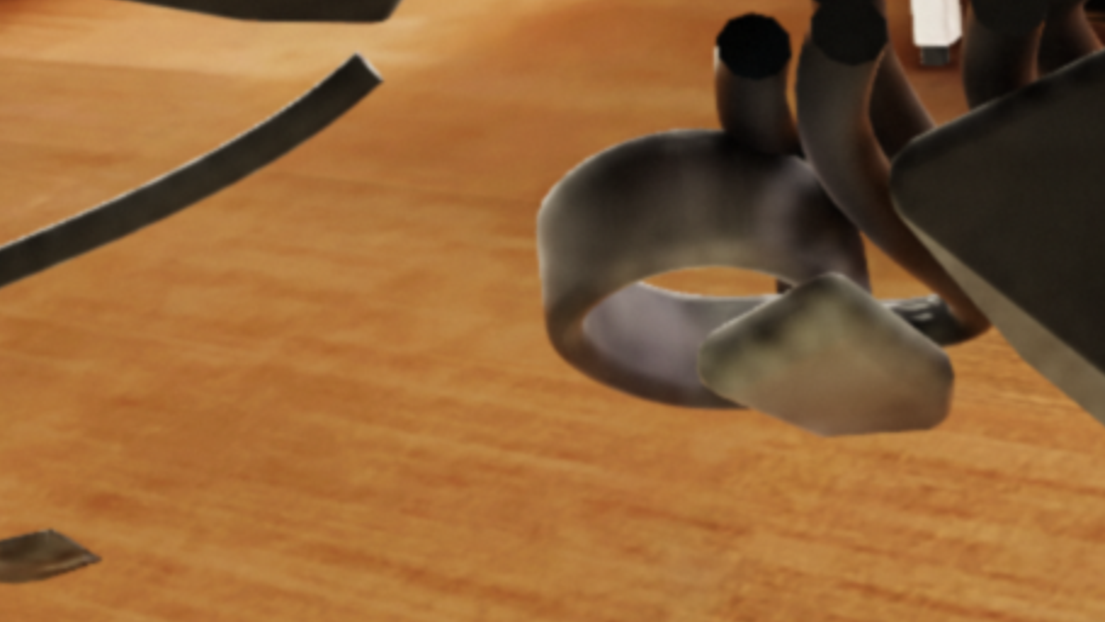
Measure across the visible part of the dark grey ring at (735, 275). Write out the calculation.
Real size ≈ 4.1 cm
Edge pixels: (537, 235), (885, 306)
Apparent size = √((885 − 537)² + (306 − 235)²) = 355 px
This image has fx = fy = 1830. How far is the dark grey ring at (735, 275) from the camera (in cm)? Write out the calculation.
Distance from the camera = focal length × real size / apparent size = 1830 × 4.1 / 355 = 21.1 cm
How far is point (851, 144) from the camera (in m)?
0.196
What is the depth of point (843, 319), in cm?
19.3
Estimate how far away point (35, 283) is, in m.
2.037
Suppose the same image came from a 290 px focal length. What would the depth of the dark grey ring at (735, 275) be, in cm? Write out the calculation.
Distance from the camera = focal length × real size / apparent size = 290 × 4.1 / 355 = 3.3 cm
